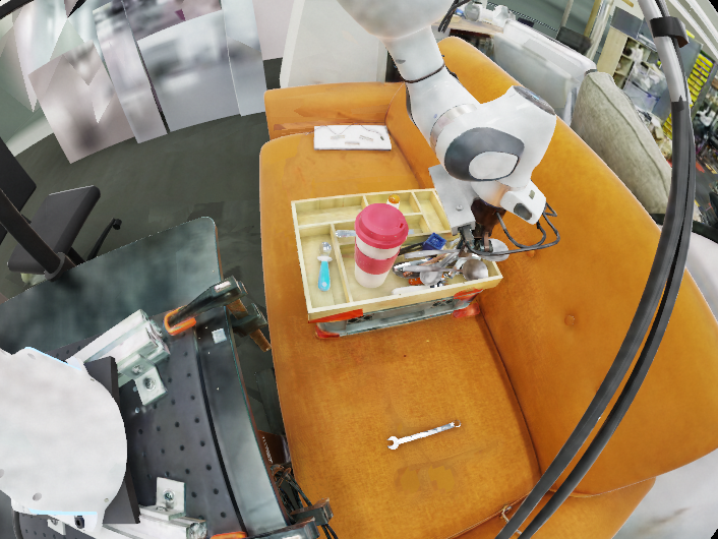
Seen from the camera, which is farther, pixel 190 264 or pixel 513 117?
pixel 190 264

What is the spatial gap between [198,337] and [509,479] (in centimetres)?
69.8

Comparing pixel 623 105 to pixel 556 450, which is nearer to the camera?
pixel 556 450

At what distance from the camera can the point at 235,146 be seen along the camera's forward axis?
186.2 cm

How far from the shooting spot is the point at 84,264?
37.0cm

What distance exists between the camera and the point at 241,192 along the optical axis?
1.603 metres

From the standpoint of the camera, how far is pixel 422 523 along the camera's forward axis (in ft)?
1.553

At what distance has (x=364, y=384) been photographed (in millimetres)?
647

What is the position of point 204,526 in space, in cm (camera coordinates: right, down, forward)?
(-14.5, 24.4, 19.2)

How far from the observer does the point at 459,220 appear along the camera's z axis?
42.0cm

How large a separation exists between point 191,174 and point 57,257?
157.2 cm

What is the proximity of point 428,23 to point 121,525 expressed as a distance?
530 millimetres

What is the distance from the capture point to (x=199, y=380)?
281 mm

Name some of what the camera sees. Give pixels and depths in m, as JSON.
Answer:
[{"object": "pink cup", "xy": [376, 266], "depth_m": 0.567}, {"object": "white board", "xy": [367, 135], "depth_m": 1.161}]

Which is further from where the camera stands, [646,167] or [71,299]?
[646,167]

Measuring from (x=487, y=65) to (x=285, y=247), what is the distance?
2.887 ft

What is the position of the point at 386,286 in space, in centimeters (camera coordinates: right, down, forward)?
(6.0, 3.6, 65.6)

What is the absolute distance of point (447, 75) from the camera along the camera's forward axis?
0.356 meters
